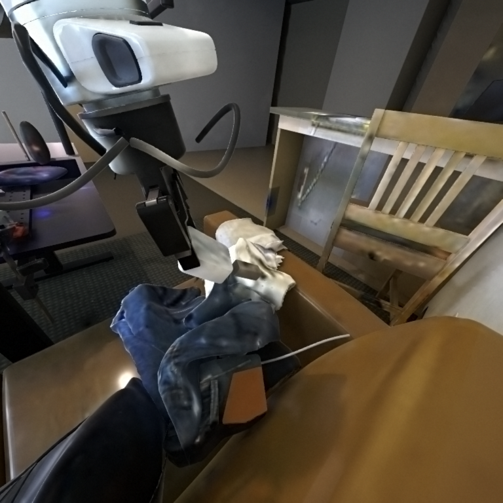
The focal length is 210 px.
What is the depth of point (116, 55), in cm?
12.0
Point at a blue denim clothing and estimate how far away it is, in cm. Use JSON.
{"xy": [172, 337], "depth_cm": 42.7}
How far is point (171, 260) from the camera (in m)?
1.517
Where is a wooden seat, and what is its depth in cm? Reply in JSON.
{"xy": [429, 251], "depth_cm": 80.1}
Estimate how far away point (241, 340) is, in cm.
32.6
